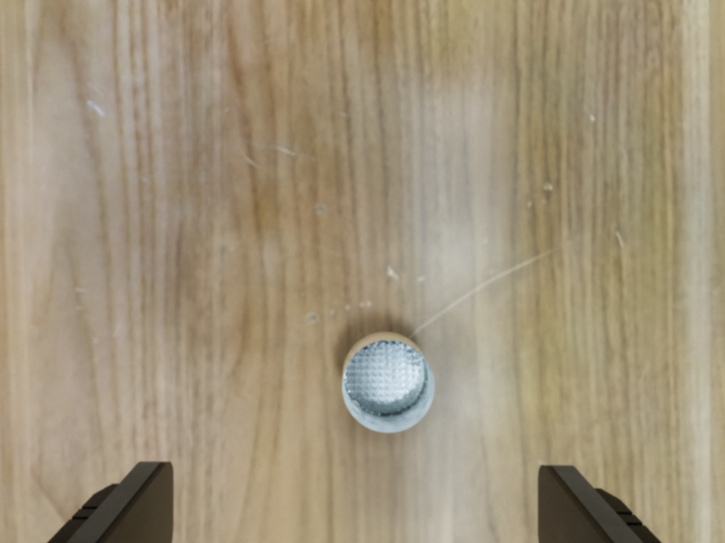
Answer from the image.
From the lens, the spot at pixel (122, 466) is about 24.1 cm away.
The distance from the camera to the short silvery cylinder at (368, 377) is 23.9 cm.
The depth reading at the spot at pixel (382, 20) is 22.8 cm.
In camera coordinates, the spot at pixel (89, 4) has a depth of 22.4 cm.
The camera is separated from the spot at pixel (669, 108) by 23.4 cm.
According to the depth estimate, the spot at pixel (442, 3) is 22.8 cm from the camera.
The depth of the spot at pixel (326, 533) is 24.5 cm.
